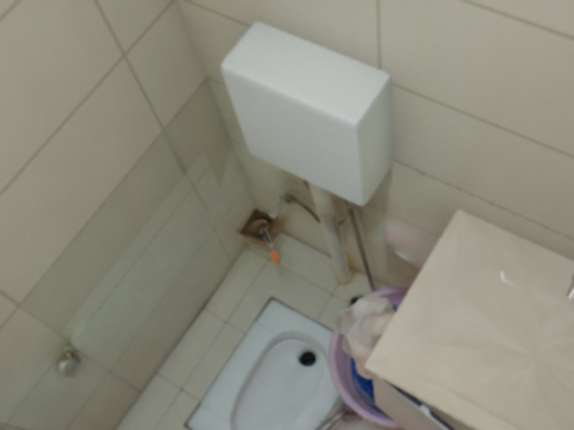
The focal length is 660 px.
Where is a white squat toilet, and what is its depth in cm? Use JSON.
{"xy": [254, 411], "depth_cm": 255.1}
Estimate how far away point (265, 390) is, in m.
2.59
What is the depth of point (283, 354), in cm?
264.2
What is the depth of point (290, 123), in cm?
156.7
